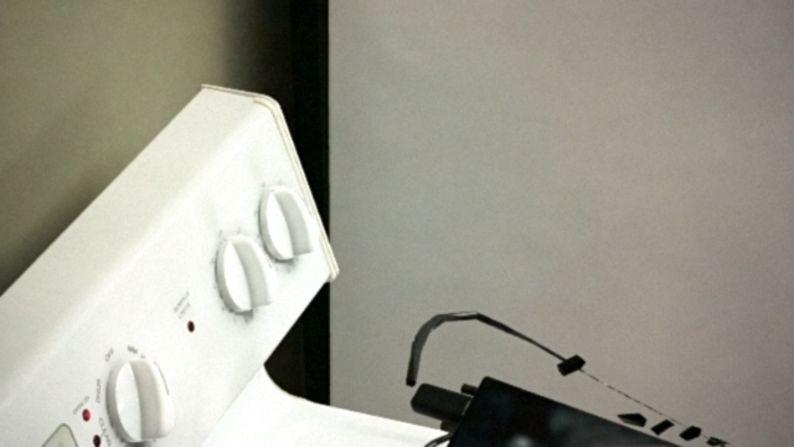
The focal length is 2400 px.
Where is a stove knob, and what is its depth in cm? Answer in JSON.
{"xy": [240, 260], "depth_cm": 154.9}
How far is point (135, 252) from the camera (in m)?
1.47
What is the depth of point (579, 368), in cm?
113.3
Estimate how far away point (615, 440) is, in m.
1.02
